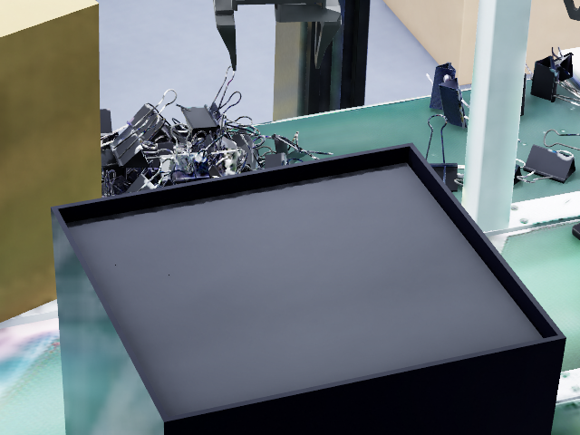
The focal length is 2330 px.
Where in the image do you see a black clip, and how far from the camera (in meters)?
[546, 161], 2.646 meters

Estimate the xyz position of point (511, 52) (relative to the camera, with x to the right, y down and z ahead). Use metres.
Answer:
(0.231, -0.172, 2.424)

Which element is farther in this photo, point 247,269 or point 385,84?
point 385,84

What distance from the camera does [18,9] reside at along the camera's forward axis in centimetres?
223.3

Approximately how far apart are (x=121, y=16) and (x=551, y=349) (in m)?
2.711

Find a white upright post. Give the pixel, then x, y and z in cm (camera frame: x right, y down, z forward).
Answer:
(498,169), at (22.5, -5.1, 250.3)

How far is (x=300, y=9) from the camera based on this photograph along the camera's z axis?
98.54 inches

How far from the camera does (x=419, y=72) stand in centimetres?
434.0

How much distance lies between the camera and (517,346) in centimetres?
186.4

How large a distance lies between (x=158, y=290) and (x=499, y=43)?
62.8 centimetres

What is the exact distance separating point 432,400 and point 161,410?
8.93 inches

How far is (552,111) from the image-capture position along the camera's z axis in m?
2.771

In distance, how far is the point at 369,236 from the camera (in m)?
2.012

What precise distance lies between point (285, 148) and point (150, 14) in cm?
191.2

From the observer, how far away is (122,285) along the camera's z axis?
6.362 feet

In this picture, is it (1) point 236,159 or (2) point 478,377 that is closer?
(2) point 478,377

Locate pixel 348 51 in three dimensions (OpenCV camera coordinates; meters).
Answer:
(0.080, -0.228, 3.186)

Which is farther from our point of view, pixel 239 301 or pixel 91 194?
pixel 91 194

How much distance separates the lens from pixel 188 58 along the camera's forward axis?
4.359 m
